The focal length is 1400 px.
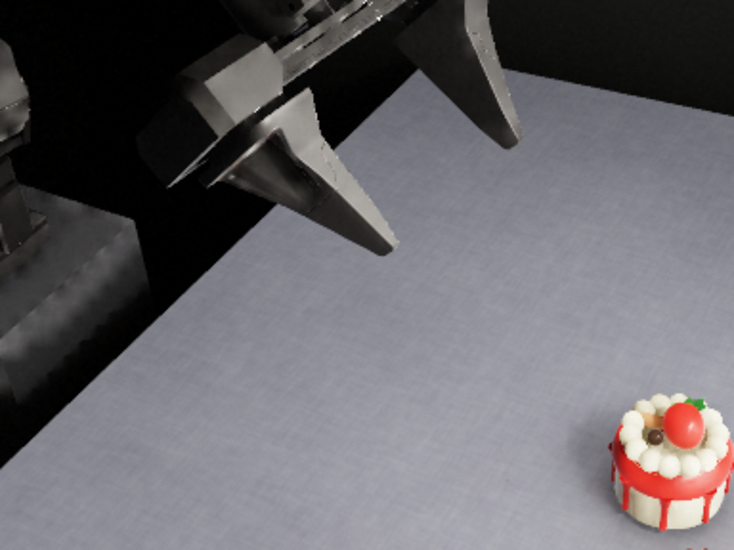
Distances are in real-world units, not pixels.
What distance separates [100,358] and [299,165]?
0.477m

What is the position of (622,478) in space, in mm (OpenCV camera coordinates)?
(132, 105, 709)

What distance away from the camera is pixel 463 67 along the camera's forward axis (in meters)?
0.611

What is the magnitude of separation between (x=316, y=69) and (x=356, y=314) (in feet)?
1.403

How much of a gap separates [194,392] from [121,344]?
184 mm

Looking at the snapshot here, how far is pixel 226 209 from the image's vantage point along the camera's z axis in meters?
2.258

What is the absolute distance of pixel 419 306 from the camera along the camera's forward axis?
874mm

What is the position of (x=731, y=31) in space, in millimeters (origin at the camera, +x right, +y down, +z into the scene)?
(265, -178, 1015)

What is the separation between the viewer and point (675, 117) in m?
1.018

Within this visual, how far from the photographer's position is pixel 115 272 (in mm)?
970

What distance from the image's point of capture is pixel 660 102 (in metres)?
1.035

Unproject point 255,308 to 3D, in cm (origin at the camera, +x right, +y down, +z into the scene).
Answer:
(-7.0, 2.1, 88.5)

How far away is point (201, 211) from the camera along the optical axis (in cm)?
225.8

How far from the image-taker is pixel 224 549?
2.406 feet

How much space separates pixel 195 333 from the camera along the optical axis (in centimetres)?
87.1
